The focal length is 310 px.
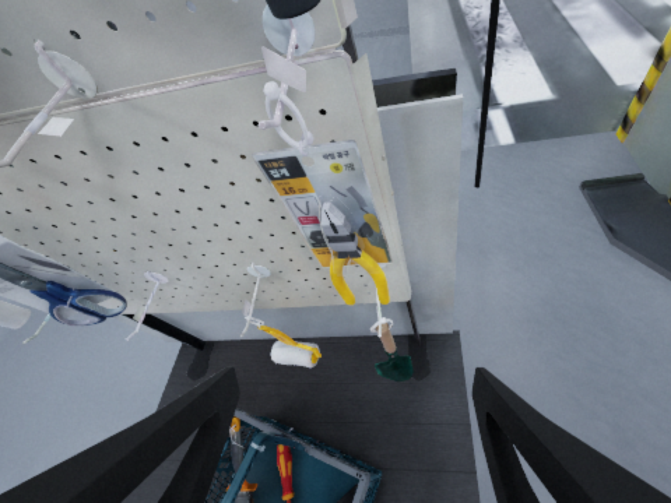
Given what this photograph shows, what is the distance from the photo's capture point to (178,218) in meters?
0.39

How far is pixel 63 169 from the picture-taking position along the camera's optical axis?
34.6cm

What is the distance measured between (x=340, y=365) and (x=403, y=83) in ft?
2.14

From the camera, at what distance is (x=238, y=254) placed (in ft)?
1.47

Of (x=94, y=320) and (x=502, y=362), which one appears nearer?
(x=94, y=320)

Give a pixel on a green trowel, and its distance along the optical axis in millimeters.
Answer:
(387, 368), 520 millimeters

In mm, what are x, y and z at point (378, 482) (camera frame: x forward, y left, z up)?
(590, -89, -446)

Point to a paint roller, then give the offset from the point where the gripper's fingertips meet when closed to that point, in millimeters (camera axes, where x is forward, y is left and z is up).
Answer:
(308, 358), offset (421, 48, -133)

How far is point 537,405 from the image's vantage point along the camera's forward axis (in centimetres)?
123.9

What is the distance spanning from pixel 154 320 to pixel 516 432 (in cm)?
83.2

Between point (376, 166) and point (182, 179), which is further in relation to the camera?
point (182, 179)

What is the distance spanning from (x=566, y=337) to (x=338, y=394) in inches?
49.93

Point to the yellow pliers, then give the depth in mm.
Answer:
(325, 210), 225 mm

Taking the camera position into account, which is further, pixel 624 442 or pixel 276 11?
pixel 624 442

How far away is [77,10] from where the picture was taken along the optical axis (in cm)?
21.9

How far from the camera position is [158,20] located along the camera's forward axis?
0.22 m

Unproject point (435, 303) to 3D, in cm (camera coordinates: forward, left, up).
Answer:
(59.0, -20.4, -10.4)

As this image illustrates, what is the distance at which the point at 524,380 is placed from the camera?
130.5 cm

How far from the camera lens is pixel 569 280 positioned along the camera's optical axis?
1477 mm

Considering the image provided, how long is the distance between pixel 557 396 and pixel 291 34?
1.64 meters
